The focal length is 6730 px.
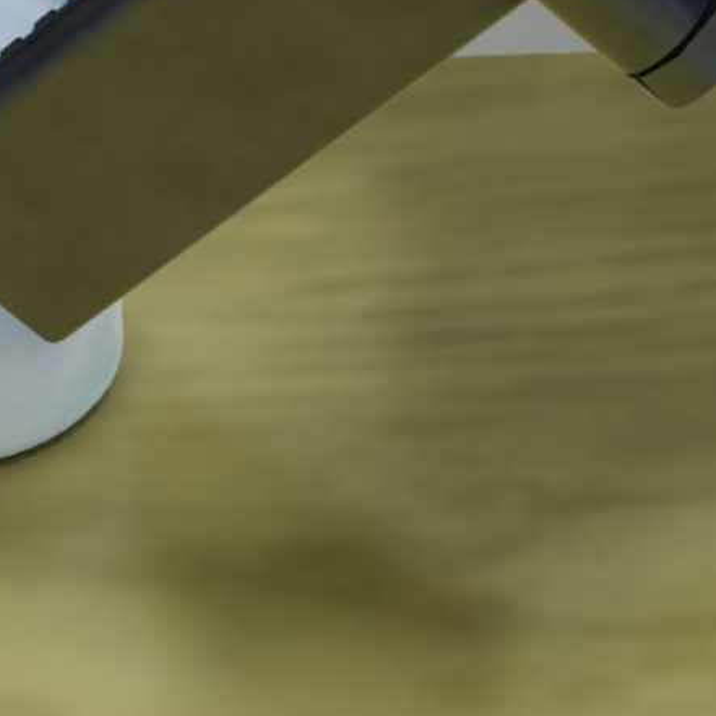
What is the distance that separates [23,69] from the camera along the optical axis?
54.6 cm

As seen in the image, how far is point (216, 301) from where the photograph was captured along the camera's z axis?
0.616m

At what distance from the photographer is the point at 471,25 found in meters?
0.535

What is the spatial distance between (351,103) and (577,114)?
0.097 metres

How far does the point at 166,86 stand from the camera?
54.3 cm

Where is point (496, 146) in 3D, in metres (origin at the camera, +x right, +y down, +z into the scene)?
(0.013, -0.020, 0.633)

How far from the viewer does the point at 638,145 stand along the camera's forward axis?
0.633m

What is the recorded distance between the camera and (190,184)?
55.0cm

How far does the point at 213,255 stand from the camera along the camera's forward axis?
0.621 metres

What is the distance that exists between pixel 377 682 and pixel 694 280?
0.062m

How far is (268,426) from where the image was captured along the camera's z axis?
23.69 inches

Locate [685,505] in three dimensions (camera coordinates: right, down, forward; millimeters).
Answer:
(29, 13, 592)

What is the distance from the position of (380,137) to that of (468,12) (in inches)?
3.98

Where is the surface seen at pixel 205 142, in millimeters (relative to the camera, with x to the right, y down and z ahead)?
(-12, -18, 547)

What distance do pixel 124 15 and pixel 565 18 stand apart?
47mm

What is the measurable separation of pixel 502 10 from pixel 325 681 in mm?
70

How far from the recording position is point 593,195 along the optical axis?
627 millimetres
